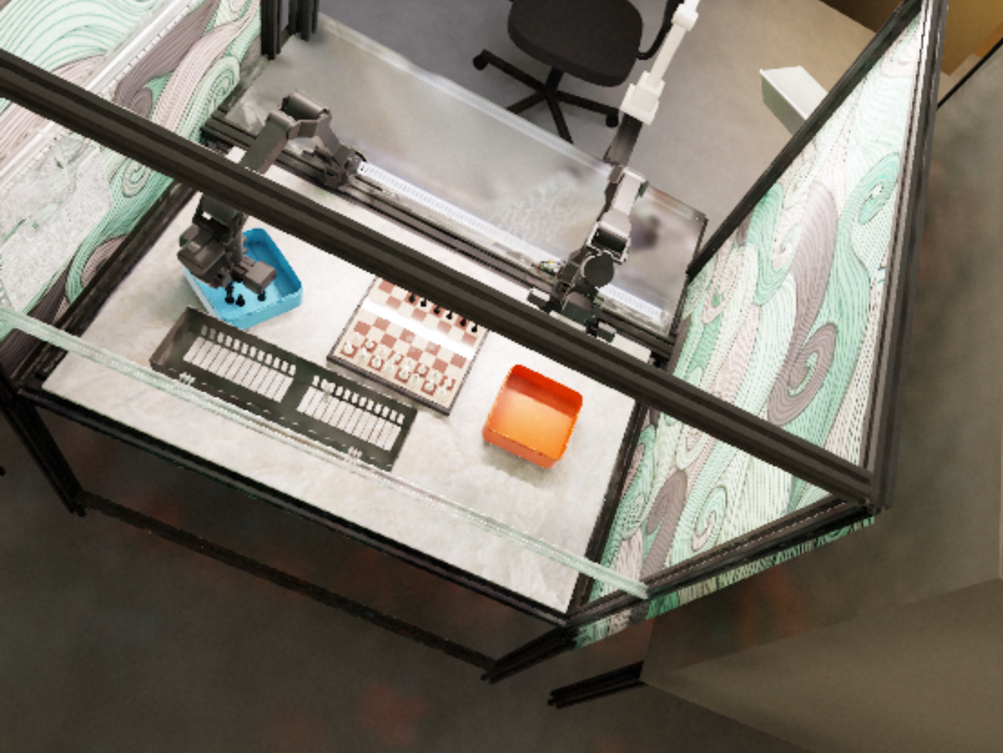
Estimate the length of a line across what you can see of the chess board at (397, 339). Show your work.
Real size: about 28.7 cm
Opposite edges: (350, 317), (469, 374)
Size in the image = sqrt((469 - 350)^2 + (374 - 317)^2) = 132 px
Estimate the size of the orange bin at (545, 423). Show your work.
Real size: about 20.1 cm
Opposite edges: (516, 455), (551, 378)
Size in the image = sqrt((551 - 516)^2 + (455 - 378)^2) = 85 px
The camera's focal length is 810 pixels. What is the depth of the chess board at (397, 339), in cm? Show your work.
Depth = focal length * real size / size in the image = 810 * 28.7 / 132 = 176.1 cm
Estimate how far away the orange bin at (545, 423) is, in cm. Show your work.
Depth = focal length * real size / size in the image = 810 * 20.1 / 85 = 191.5 cm
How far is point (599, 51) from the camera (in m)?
2.864
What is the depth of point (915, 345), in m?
1.277
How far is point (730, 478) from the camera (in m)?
1.318
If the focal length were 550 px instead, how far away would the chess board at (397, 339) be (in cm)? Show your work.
Depth = focal length * real size / size in the image = 550 * 28.7 / 132 = 119.6 cm
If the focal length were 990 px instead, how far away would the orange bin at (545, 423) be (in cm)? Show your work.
Depth = focal length * real size / size in the image = 990 * 20.1 / 85 = 234.1 cm
